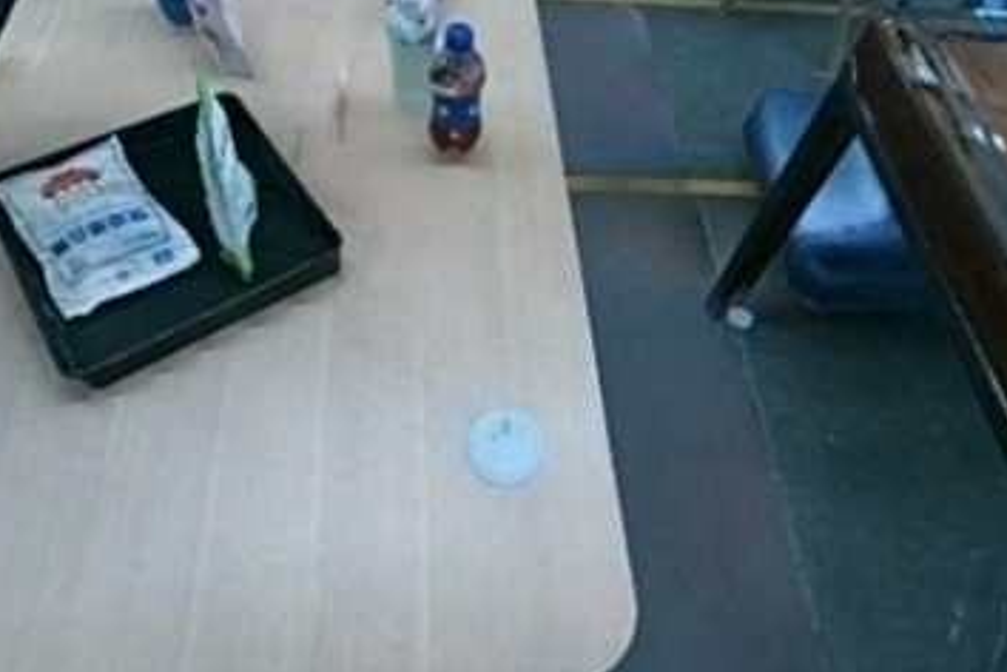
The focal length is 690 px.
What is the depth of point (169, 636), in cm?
53.9
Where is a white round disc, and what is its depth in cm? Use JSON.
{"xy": [487, 445], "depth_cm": 64.2}
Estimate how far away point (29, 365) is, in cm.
64.8
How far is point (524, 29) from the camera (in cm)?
97.3
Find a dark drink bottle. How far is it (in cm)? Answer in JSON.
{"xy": [459, 135], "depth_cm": 79.7}
